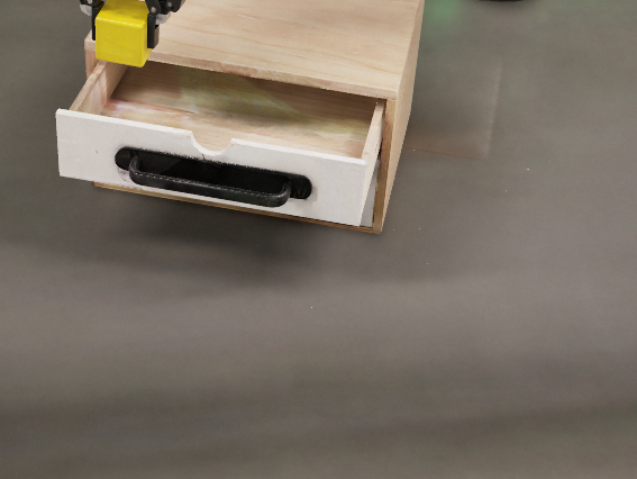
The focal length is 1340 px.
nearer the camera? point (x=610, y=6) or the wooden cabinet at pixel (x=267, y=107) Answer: the wooden cabinet at pixel (x=267, y=107)
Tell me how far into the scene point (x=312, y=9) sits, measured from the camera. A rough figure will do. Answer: approx. 5 ft
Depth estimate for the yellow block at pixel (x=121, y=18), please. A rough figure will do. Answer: approx. 4 ft
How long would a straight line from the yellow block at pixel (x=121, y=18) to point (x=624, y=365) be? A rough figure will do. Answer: approx. 2 ft
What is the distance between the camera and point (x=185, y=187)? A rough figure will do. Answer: approx. 4 ft
